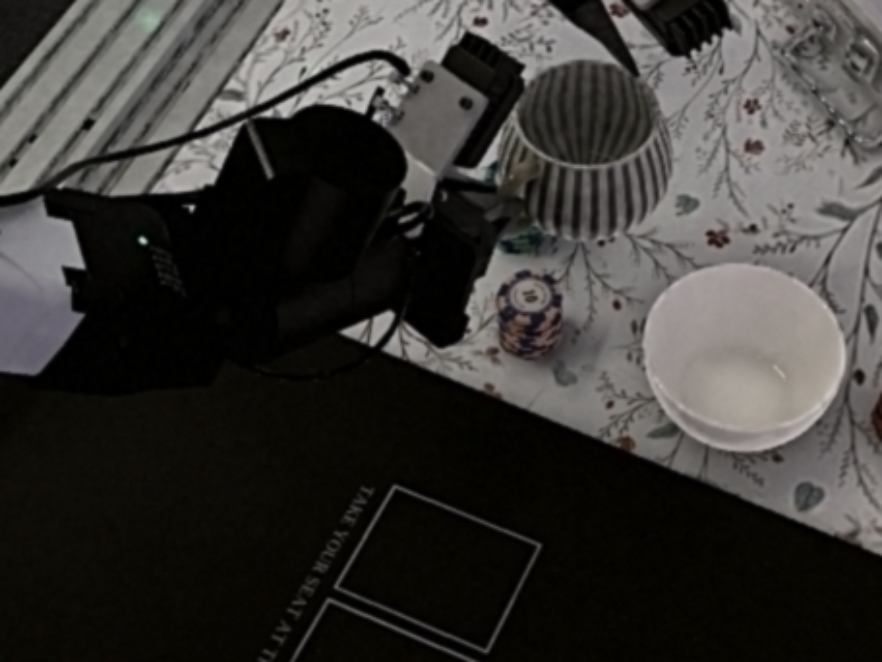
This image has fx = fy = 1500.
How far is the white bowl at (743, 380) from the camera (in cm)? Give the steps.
True size ≈ 12.1 cm
Edge pixels: (644, 357), (844, 357)
Size in the image = 844 - 644 = 200 px
Distance = focal length × true size / size in the image = 1500 × 12.1 / 200 = 90.8 cm
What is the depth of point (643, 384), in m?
0.949
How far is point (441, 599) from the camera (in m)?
0.845
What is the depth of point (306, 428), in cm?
91.2
